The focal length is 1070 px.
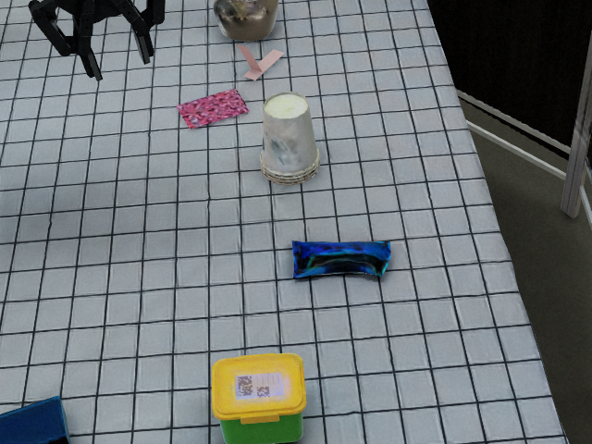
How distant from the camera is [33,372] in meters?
1.12

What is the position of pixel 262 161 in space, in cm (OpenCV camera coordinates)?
(-4.1, -7.4, 131.2)

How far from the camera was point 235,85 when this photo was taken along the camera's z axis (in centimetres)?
145.8

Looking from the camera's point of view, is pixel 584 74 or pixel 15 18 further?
pixel 584 74

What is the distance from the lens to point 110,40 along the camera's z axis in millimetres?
1555

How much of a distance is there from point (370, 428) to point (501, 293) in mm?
226

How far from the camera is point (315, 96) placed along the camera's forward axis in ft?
4.69

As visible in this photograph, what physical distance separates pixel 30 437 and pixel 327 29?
30.46 inches

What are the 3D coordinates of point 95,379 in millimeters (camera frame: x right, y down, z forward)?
(-207, 163, 1105)

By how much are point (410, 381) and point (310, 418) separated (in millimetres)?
109

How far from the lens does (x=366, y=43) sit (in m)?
1.51

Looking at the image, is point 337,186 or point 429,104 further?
point 429,104

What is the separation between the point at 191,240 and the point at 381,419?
1.087 ft

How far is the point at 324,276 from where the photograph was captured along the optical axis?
1.19 metres

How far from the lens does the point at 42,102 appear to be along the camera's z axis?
1.46 meters

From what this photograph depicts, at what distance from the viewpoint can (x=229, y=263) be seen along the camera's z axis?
121.6 cm
